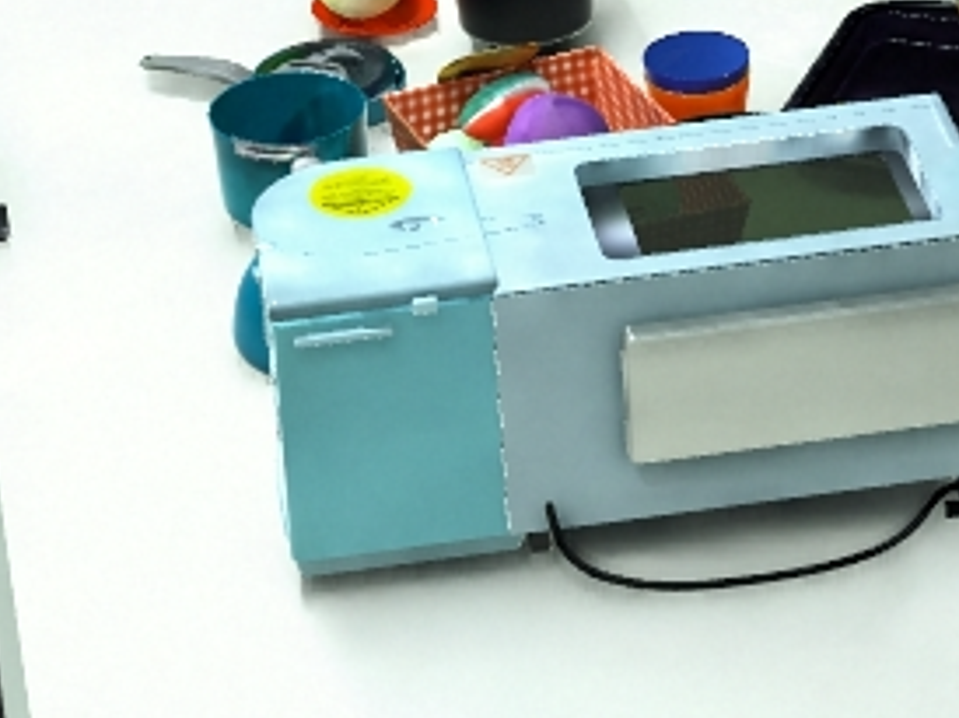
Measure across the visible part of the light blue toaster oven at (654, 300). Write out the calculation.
Real size ≈ 24.5 cm
Opposite edges: (633, 129), (681, 511)
Size in the image = √((681 - 633)² + (511 - 129)²) = 385 px
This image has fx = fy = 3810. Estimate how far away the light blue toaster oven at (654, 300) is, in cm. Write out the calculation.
Distance from the camera = focal length × real size / size in the image = 3810 × 24.5 / 385 = 242.5 cm
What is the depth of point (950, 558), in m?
2.344
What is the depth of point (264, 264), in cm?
229.5
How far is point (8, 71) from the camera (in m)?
2.990
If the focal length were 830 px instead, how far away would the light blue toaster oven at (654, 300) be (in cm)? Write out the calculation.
Distance from the camera = focal length × real size / size in the image = 830 × 24.5 / 385 = 52.8 cm
